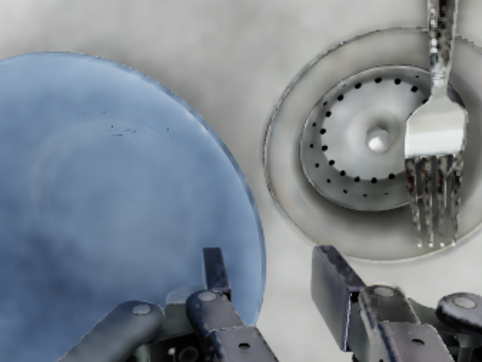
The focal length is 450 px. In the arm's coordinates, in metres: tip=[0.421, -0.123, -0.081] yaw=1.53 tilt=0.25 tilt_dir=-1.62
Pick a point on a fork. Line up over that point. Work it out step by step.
Fork: at (429, 132)
Spot straight below the gripper: (265, 261)
Error right in the image ≈ 0.068 m
Error up in the image ≈ 0.039 m
Image right, in the arm's axes = (cos(yaw), sin(yaw)) = (cos(1.53), sin(1.53)) = (0.041, 0.999)
Image up, in the arm's axes = (-sin(yaw), cos(yaw)) = (-0.999, 0.041)
Move = error right × image right + error up × image up = 0.068 × (0.041, 0.999) + 0.039 × (-0.999, 0.041) = (-0.036, 0.070) m
New position = tip + move = (0.421, -0.123) + (-0.036, 0.070) = (0.385, -0.053) m
Distance to move = √((-0.036)² + 0.070²) = 0.079 m
Lined up before the move (within 0.02 m)? 0.079 ≥ 0.02, so no
